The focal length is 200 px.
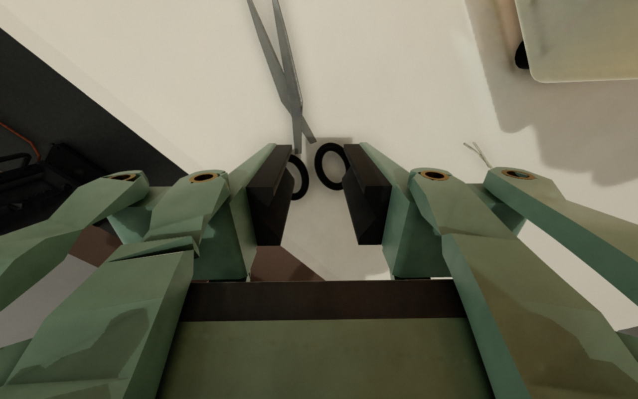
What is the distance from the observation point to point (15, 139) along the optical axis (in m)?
0.48

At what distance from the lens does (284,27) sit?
0.304 feet

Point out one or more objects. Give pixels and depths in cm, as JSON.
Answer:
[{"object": "scissors", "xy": [294, 97], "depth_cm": 10.7}]

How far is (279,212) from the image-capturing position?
0.238ft

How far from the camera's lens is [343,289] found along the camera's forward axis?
25 millimetres

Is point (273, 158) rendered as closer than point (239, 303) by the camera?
No

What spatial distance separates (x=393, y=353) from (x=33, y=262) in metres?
0.04

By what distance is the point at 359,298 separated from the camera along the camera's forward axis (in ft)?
0.08

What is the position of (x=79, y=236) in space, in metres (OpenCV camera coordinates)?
(-1.310, 0.201, 1.090)

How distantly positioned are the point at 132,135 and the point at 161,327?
0.65 metres

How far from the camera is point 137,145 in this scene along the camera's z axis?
0.49 meters

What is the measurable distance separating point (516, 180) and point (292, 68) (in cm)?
10.2

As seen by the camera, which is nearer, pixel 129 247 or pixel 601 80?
pixel 129 247

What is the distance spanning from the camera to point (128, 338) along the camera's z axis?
0.054ft

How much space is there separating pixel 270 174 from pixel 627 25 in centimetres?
11.8

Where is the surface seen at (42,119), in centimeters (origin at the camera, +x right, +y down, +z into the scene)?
(-63.8, -18.4, 45.9)

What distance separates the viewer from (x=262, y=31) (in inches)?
3.73
